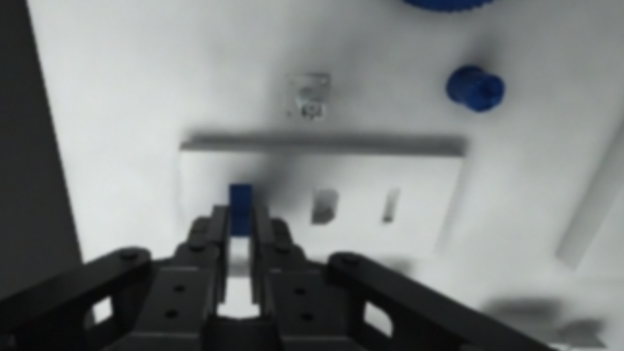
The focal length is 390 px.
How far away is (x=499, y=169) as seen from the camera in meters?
0.188

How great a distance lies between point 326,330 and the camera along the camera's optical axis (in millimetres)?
72

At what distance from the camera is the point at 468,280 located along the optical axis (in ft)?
0.712

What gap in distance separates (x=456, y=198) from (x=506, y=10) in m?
0.077

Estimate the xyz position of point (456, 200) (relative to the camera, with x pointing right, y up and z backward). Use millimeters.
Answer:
(63, -12, -193)

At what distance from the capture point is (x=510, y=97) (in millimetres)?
173

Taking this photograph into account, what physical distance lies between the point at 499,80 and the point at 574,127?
0.055m

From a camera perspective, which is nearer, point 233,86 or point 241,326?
point 241,326

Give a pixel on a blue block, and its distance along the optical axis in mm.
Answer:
(245,192), 157 mm

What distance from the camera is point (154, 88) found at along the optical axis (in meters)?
0.145

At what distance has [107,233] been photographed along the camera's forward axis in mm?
170

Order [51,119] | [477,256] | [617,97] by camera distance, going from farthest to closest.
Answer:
[477,256] → [617,97] → [51,119]

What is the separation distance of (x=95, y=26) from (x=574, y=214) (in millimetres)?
222

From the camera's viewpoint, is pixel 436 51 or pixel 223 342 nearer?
pixel 223 342

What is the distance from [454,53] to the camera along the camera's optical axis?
0.161 m

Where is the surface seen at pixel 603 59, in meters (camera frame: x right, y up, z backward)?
(0.107, 0.043, -0.173)

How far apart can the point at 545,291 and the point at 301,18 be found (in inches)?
7.50

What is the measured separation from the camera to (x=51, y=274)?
0.597 feet
